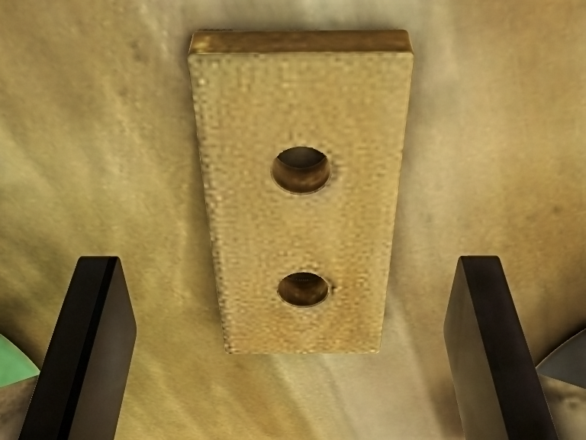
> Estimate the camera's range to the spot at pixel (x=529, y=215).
Roughly 16.1 cm.
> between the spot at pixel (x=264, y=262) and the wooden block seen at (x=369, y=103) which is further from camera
The spot at pixel (x=264, y=262).
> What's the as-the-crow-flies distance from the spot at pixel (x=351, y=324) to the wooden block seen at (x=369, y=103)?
Roughly 6.6 cm.
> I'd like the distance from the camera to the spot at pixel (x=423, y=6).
Roughly 12.6 cm.
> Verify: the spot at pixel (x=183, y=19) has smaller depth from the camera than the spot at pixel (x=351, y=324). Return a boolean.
True
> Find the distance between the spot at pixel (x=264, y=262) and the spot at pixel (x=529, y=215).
Roughly 6.4 cm.
